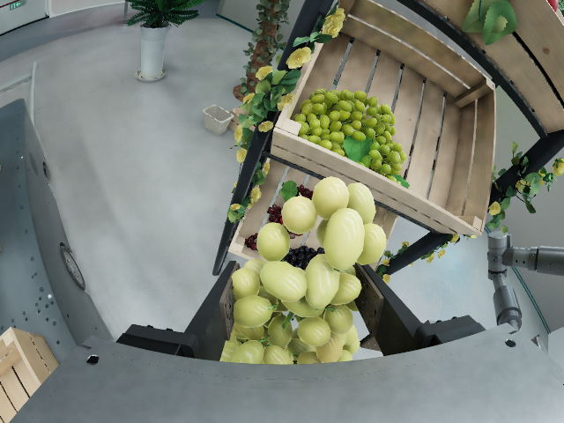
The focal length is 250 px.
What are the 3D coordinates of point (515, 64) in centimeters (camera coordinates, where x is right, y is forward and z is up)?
(32.9, 19.1, 20.7)

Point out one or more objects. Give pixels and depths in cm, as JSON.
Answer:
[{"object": "flower garland", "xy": [233, 213], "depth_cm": 60.4}, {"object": "wicker basket", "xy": [213, 114], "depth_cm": 161.8}]

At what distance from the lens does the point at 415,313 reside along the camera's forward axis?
1303 millimetres

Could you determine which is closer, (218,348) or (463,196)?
(218,348)

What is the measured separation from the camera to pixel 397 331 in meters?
0.09

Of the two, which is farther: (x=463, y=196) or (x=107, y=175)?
(x=107, y=175)

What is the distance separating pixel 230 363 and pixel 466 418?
2.42 inches

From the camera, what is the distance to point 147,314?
0.86 m

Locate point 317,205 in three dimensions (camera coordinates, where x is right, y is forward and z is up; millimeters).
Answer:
(16, 109, 3)

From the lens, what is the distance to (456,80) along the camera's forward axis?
459mm

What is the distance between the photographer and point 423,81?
530 mm

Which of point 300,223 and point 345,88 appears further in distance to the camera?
point 345,88

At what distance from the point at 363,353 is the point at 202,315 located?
1.27m

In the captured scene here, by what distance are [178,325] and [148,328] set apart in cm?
100.0

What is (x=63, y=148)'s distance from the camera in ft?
3.65

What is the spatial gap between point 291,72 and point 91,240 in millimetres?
1160

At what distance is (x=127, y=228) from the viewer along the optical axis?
1.03 m

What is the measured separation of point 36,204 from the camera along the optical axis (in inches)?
21.75
